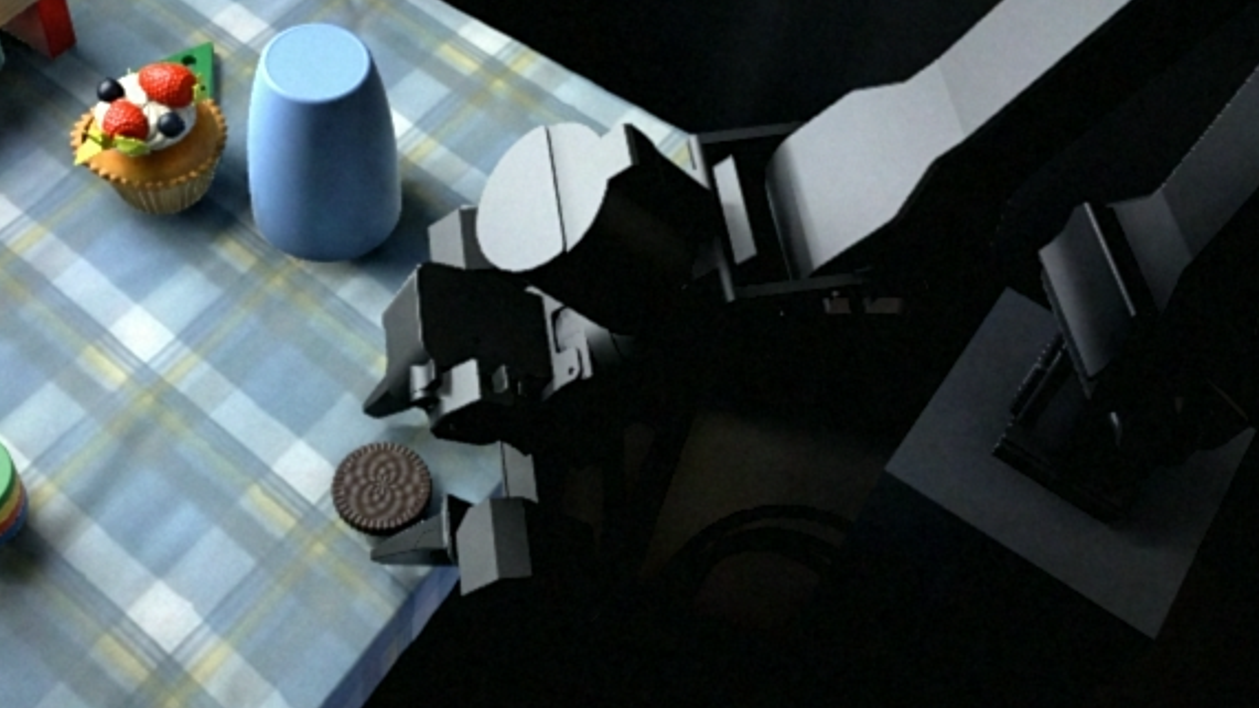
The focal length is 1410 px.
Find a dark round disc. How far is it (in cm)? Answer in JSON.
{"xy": [373, 503], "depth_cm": 63.4}
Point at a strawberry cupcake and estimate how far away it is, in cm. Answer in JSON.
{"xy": [128, 140], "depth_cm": 67.0}
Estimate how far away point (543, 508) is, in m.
0.554
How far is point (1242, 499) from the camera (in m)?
1.407
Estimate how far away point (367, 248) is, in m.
0.720
